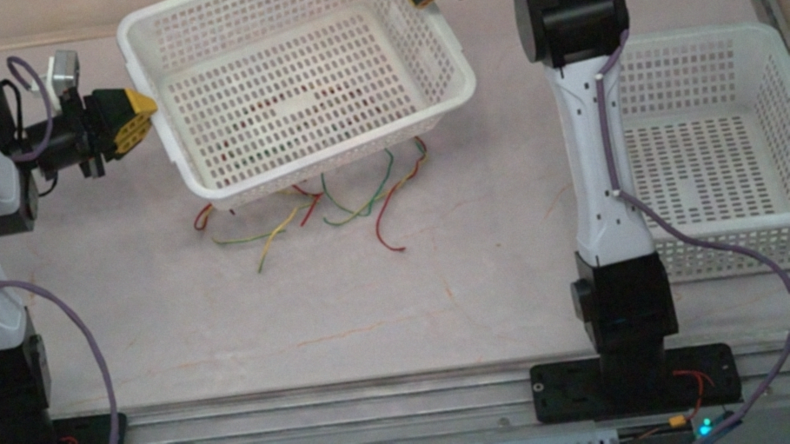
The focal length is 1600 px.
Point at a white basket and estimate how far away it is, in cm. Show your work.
Position in the image: (142, 32)
Edge pixels: (151, 122), (438, 8)
Size in the image = √((438 - 151)² + (122 - 8)²) = 309 px
Actual size ≈ 35.5 cm
Depth = focal length × actual size / size in the image = 1600 × 35.5 / 309 = 183.8 cm
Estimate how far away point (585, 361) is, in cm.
159.7
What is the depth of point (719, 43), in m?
2.019
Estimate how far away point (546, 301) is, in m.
1.695
